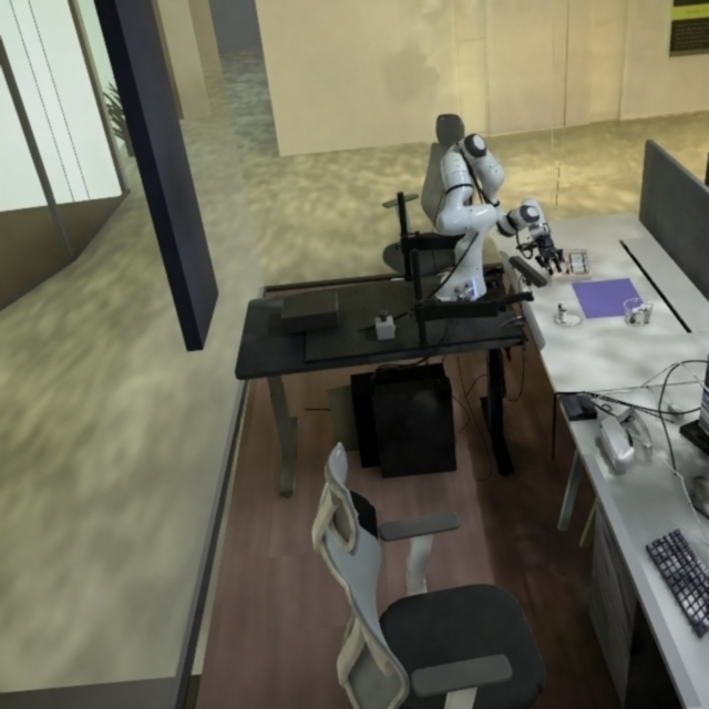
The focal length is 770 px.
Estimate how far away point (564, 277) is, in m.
3.55
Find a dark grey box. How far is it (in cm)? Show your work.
Location: (304, 309)
Edges: (281, 315), (338, 308)
Size in the image = sqrt((338 - 281)^2 + (315 - 308)^2) = 57 px
Actual size ≈ 24.9 cm
Depth = focal length * actual size / size in the image = 770 * 24.9 / 57 = 336.4 cm
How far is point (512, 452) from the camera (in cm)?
368.3
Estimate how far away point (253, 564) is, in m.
3.26
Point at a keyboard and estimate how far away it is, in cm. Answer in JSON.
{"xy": [670, 547], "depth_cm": 214.1}
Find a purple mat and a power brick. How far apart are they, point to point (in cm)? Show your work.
Purple mat: pixel (602, 302), depth ≈ 335.4 cm
Power brick: pixel (574, 412), depth ≈ 268.0 cm
Offset across the image ≈ 52.9 cm
Depth offset = 335.4 - 268.0 = 67.4 cm
Straight-line distance = sqrt(offset across the image^2 + depth offset^2) = sqrt(52.9^2 + 67.4^2) = 85.7 cm
